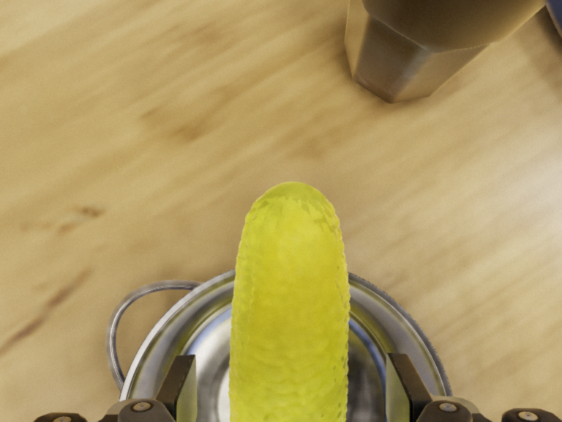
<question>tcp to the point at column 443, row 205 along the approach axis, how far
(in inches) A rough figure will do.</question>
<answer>3 in</answer>
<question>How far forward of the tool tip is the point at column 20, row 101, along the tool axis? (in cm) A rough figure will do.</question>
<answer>9 cm</answer>
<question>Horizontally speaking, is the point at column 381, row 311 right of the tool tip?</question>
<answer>Yes</answer>
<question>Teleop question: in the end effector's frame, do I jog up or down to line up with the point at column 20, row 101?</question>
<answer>Up</answer>
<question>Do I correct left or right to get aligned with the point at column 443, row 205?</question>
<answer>Right</answer>
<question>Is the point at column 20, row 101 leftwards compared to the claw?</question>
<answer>Yes</answer>
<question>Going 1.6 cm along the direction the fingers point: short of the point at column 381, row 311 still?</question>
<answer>Yes</answer>
